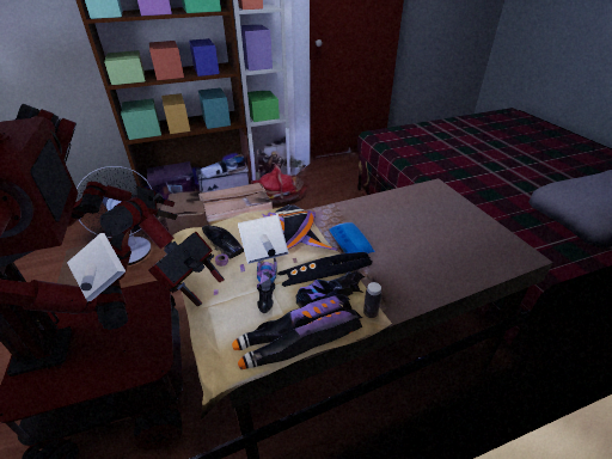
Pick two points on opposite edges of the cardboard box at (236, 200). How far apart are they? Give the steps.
True size ≈ 26.9 cm
Edge pixels: (204, 209), (266, 193)
Apparent size = √((266 − 204)² + (209 − 193)²) = 64 px
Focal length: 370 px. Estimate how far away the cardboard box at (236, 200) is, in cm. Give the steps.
Distance = focal length × true size / apparent size = 370 × 26.9 / 64 = 155.5 cm
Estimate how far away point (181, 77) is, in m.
2.323
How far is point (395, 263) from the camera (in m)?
1.287
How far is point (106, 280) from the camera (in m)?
0.613
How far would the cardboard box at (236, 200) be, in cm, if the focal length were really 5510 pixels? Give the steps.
Distance = focal length × true size / apparent size = 5510 × 26.9 / 64 = 2315.9 cm
